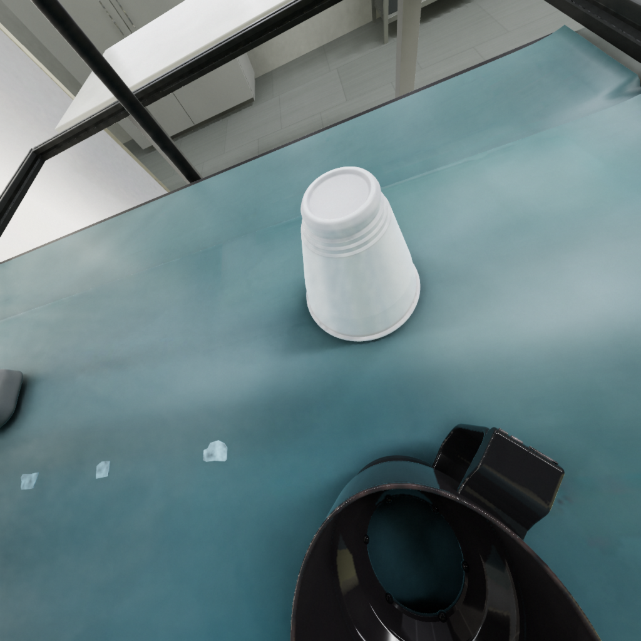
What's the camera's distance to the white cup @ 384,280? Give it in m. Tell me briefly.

Maybe 0.107 m.

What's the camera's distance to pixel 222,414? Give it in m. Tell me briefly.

Maybe 0.155 m.

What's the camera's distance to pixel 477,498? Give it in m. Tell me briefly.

Maybe 0.063 m.

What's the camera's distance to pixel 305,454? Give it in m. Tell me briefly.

Maybe 0.132 m.

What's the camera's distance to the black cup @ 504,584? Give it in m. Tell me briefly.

Maybe 0.077 m.

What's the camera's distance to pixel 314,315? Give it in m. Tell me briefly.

Maybe 0.158 m.

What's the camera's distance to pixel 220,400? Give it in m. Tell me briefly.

0.160 m or so.

